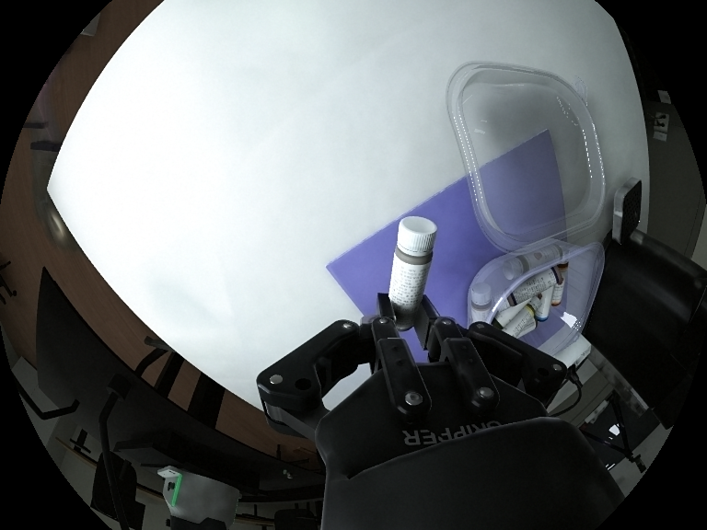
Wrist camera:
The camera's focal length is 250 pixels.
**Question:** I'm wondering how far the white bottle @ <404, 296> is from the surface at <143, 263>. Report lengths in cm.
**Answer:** 24.2 cm

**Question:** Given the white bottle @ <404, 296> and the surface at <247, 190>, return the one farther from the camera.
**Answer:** the surface at <247, 190>

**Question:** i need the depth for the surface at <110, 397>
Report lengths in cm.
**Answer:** 19.4 cm

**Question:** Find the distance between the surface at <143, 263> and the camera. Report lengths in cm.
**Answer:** 18.2 cm

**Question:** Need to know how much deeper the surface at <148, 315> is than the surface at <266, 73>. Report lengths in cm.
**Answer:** 7.5 cm

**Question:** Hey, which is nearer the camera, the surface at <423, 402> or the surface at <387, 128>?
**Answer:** the surface at <423, 402>

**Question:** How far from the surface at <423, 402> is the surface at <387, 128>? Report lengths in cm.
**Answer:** 17.4 cm

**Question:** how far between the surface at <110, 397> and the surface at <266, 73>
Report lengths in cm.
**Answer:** 44.6 cm

